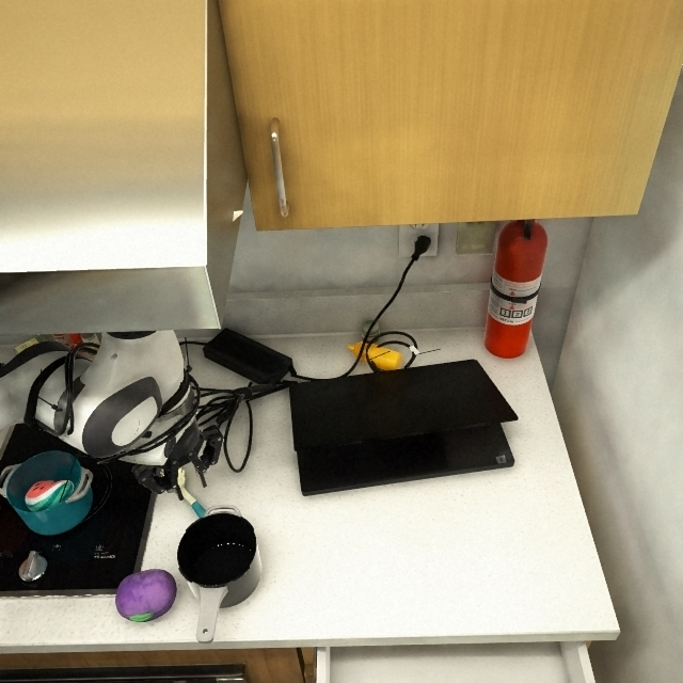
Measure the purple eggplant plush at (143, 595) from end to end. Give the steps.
Real size ≈ 8.5 cm
Edge pixels: (115, 603), (176, 588)
Size in the image = √((176 - 115)² + (603 - 588)²) = 63 px
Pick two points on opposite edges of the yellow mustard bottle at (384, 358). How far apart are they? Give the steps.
Real size ≈ 6.7 cm
Edge pixels: (367, 352), (401, 364)
Size in the image = √((401 - 367)² + (364 - 352)²) = 36 px
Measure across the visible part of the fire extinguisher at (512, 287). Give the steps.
Real size ≈ 8.6 cm
Edge pixels: (489, 283), (538, 292)
Size in the image = √((538 - 489)² + (292 - 283)²) = 50 px
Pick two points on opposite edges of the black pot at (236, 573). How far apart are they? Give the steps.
Real size ≈ 10.7 cm
Edge pixels: (186, 581), (260, 561)
Size in the image = √((260 - 186)² + (581 - 561)²) = 77 px
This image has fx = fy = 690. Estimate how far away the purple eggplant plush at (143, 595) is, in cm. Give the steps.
Distance from the camera = focal length × real size / size in the image = 690 × 8.5 / 63 = 93.1 cm
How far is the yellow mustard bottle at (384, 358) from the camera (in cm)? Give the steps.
Distance from the camera = focal length × real size / size in the image = 690 × 6.7 / 36 = 128.4 cm
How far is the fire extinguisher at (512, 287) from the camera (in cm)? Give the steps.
Distance from the camera = focal length × real size / size in the image = 690 × 8.6 / 50 = 118.7 cm
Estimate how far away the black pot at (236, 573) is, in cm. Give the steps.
Distance from the camera = focal length × real size / size in the image = 690 × 10.7 / 77 = 95.9 cm
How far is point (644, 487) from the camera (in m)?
1.029
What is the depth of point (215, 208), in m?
0.593
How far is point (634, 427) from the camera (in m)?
1.055
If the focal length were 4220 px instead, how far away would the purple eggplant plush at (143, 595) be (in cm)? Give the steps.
Distance from the camera = focal length × real size / size in the image = 4220 × 8.5 / 63 = 569.4 cm
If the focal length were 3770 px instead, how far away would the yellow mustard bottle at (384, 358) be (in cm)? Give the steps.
Distance from the camera = focal length × real size / size in the image = 3770 × 6.7 / 36 = 701.6 cm
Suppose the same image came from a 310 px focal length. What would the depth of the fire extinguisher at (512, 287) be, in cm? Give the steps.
Distance from the camera = focal length × real size / size in the image = 310 × 8.6 / 50 = 53.3 cm
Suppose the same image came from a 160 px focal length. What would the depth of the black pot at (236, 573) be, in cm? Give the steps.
Distance from the camera = focal length × real size / size in the image = 160 × 10.7 / 77 = 22.2 cm
